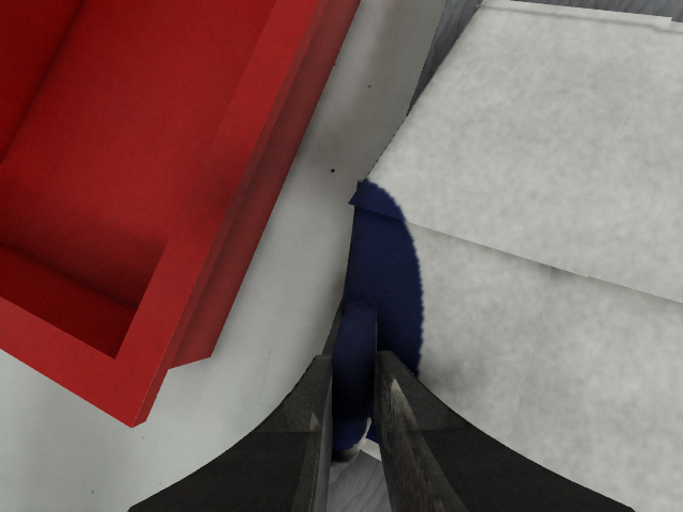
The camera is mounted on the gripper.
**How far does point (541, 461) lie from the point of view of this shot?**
around 88mm

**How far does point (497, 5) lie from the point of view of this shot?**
around 104mm

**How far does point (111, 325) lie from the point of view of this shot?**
around 169mm

